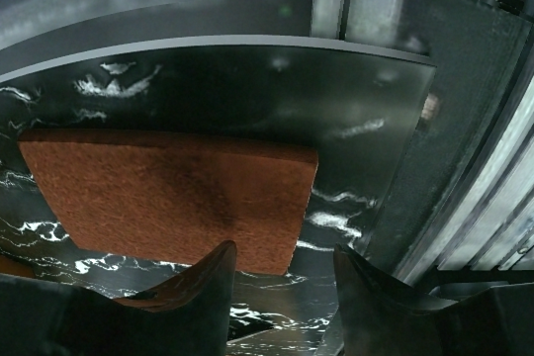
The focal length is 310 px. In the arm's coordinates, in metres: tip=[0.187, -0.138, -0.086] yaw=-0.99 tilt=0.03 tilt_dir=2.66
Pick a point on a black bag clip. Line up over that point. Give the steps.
Black bag clip: pixel (249, 329)
Where the gripper would land: (288, 220)
Error right in the image ≈ -0.045 m
Error up in the image ≈ -0.206 m
Image right, in the arm's axes = (cos(yaw), sin(yaw)) = (cos(-0.99), sin(-0.99)) = (0.549, -0.836)
Image up, in the arm's axes = (-sin(yaw), cos(yaw)) = (0.836, 0.549)
Move = error right · image right + error up · image up = -0.045 · (0.549, -0.836) + (-0.206) · (0.836, 0.549) = (-0.197, -0.075) m
New position = tip + move = (0.187, -0.138) + (-0.197, -0.075) = (-0.010, -0.213) m
Distance to move = √((-0.197)² + (-0.075)²) = 0.211 m
Lined up to begin with (within 0.02 m)? 0.211 ≥ 0.02, so no
